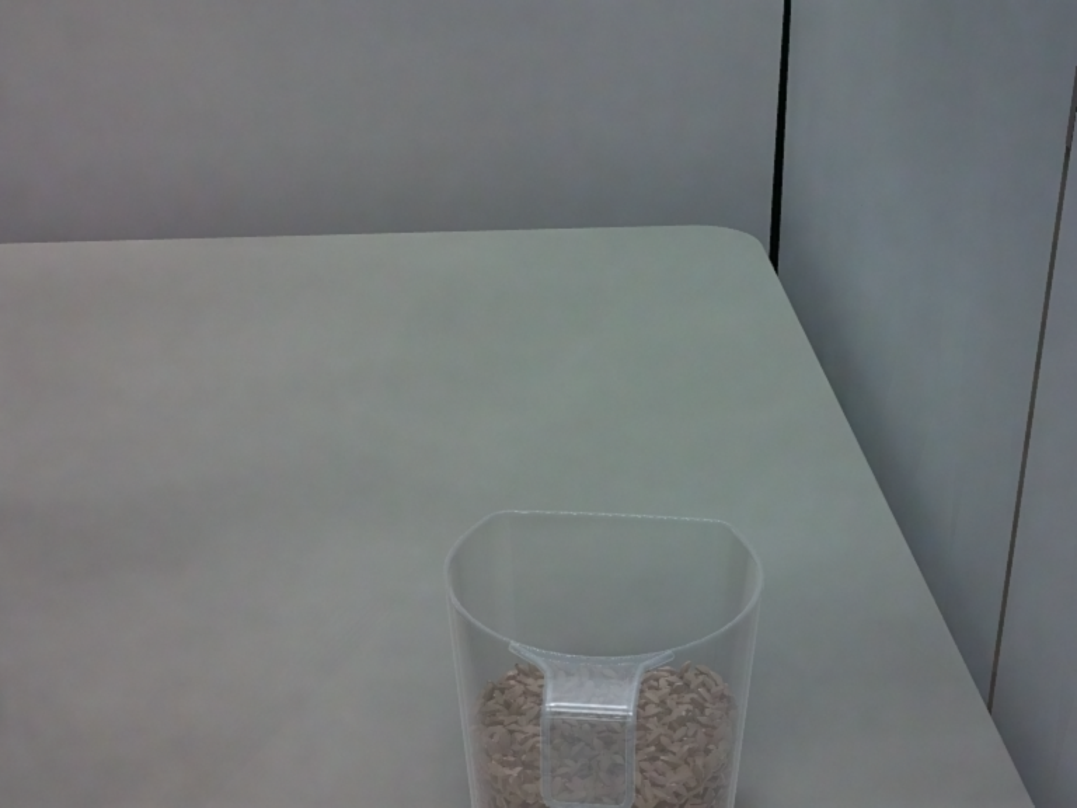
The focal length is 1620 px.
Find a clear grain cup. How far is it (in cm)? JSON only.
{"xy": [614, 627], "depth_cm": 39.0}
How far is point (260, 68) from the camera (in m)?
0.773
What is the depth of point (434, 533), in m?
0.531
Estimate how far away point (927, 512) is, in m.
0.527
